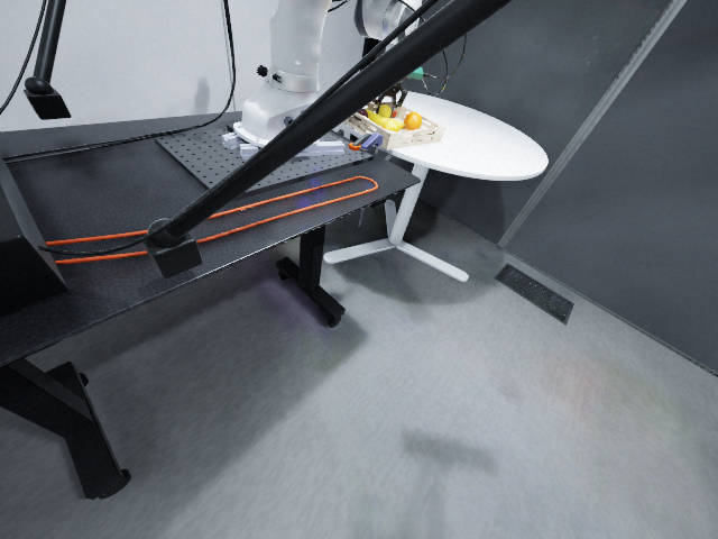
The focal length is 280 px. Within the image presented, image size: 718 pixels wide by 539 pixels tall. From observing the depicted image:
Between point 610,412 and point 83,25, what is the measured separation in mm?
2598

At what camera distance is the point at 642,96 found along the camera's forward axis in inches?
48.77

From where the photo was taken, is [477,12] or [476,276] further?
[476,276]

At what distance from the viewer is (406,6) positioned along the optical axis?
0.79 metres

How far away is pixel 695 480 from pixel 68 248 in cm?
206.3

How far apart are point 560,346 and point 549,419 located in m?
0.45

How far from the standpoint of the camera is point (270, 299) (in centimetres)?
131.7

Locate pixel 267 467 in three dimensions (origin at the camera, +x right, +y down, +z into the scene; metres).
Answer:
(-0.289, 0.626, 0.872)

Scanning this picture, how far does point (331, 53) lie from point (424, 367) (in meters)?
1.93

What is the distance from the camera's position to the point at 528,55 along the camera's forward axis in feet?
4.70

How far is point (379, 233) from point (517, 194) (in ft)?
2.96

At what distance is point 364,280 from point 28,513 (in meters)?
1.32

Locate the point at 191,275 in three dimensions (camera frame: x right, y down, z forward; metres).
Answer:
(-0.244, 0.009, 0.400)

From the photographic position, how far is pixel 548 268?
182.5 cm

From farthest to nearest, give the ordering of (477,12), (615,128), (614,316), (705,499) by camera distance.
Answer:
(614,316) → (615,128) → (705,499) → (477,12)

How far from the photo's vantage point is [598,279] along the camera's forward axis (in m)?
1.66

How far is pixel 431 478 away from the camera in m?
0.93

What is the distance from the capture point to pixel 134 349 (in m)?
1.04

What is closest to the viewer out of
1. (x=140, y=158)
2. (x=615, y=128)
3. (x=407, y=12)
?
(x=140, y=158)

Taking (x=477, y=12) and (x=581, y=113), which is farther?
(x=581, y=113)

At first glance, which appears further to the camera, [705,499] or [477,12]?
[705,499]

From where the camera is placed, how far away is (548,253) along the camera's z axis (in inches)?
70.19

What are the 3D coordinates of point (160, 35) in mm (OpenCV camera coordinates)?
(-819, -967, 1140)
